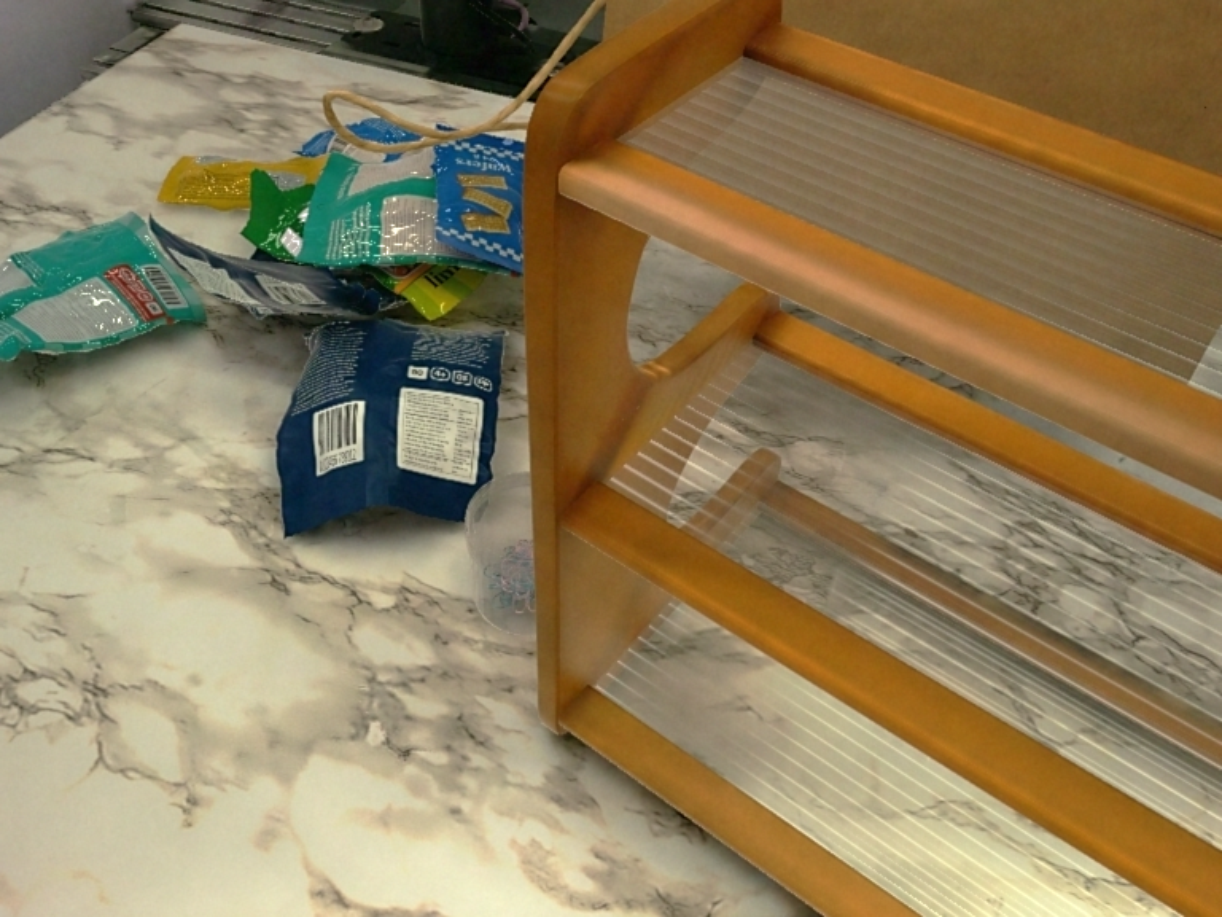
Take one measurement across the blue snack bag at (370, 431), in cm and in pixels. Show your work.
Actual size ≈ 11.5 cm
Edge pixels: (281, 423), (496, 444)
Size in the image = √((496 − 281)² + (444 − 423)²) = 216 px
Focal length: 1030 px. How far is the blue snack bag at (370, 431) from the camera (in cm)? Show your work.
Depth = focal length × actual size ÷ size in the image = 1030 × 11.5 ÷ 216 = 54.8 cm
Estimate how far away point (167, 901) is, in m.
0.408
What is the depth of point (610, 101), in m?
0.252
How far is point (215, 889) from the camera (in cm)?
41.3
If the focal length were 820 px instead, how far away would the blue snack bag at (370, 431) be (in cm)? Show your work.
Depth = focal length × actual size ÷ size in the image = 820 × 11.5 ÷ 216 = 43.7 cm
